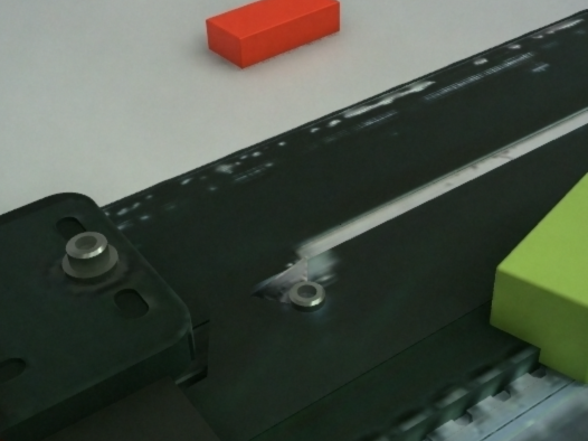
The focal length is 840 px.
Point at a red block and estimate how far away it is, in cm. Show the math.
Position in the image: (247, 37)
Edge pixels: (209, 49), (339, 3)
Size in pixels = sqrt((339 - 209)**2 + (49 - 3)**2) = 138 px
Real size ~ 5.6 cm
Depth = focal length * real size / size in pixels = 840 * 5.6 / 138 = 34.1 cm
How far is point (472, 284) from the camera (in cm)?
21.2
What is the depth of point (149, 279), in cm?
20.0
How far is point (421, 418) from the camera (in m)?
0.181
